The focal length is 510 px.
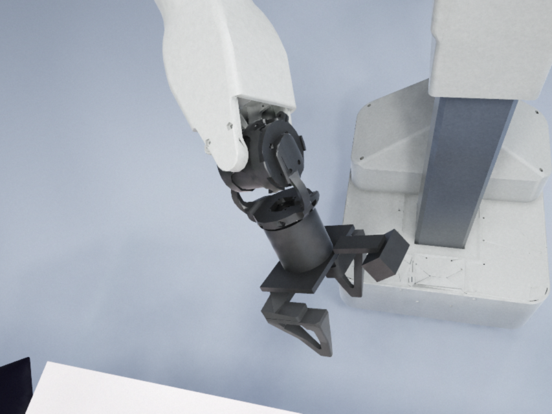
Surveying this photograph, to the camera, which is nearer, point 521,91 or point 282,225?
point 282,225

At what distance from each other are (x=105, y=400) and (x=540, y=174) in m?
1.065

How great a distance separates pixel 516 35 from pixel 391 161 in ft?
1.974

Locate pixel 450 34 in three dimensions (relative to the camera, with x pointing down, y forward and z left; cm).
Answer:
(-24.4, 72.2, -24.6)

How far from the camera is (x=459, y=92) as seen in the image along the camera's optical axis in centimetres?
81.2

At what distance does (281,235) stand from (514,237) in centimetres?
98.2

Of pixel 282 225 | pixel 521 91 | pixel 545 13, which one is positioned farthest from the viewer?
pixel 521 91

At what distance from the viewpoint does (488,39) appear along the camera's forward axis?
2.353ft

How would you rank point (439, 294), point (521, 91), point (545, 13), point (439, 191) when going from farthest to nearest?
1. point (439, 294)
2. point (439, 191)
3. point (521, 91)
4. point (545, 13)

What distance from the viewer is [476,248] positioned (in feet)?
4.191

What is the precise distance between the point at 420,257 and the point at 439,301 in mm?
116

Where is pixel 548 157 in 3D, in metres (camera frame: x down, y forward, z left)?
(-0.121, 1.255, -0.666)

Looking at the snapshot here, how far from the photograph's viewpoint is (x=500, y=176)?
1.249 metres

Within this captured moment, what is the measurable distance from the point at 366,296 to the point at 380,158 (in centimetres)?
36.5

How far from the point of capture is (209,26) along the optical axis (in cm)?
45.8

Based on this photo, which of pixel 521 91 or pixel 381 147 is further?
pixel 381 147

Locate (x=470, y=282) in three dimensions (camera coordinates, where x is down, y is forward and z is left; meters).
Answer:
(0.182, 1.233, -0.469)

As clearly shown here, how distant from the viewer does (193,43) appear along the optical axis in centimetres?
47.1

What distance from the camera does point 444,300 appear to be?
1264 mm

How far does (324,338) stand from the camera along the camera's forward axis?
506 millimetres

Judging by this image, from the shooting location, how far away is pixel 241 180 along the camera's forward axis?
0.472m

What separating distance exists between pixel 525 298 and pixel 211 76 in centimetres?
102.9

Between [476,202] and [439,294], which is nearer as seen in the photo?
[476,202]
